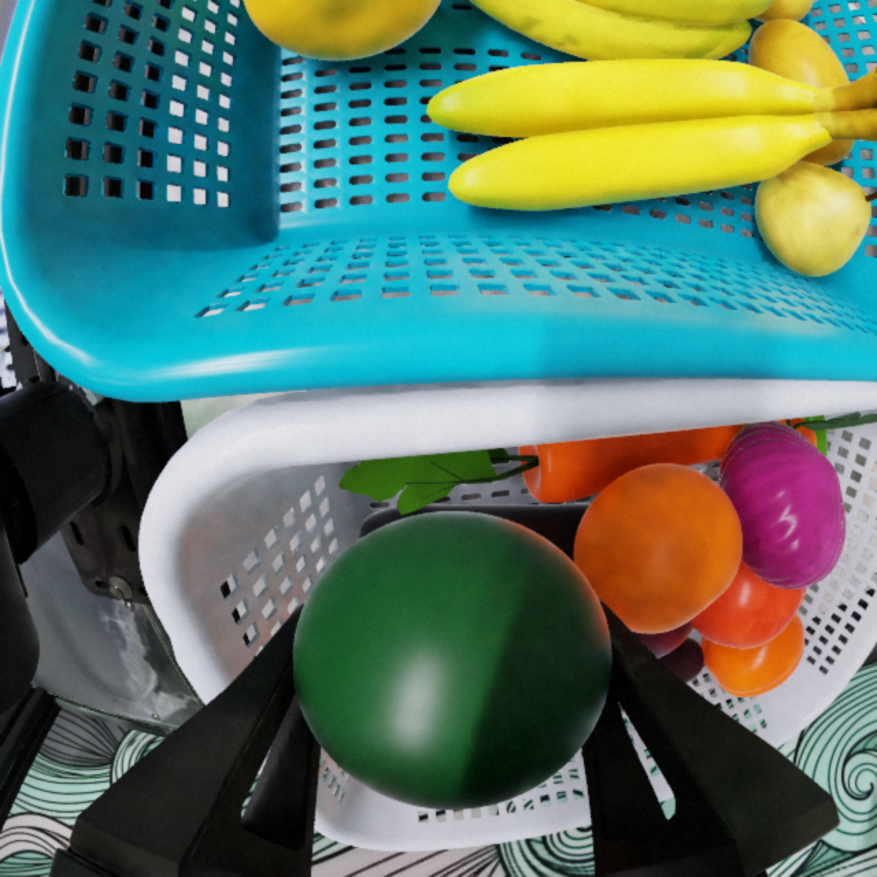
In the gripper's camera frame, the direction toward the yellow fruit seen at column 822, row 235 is up.
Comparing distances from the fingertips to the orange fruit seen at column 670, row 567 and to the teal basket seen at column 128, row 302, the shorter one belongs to the orange fruit.
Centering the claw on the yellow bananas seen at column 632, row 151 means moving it three inches right and five inches up.
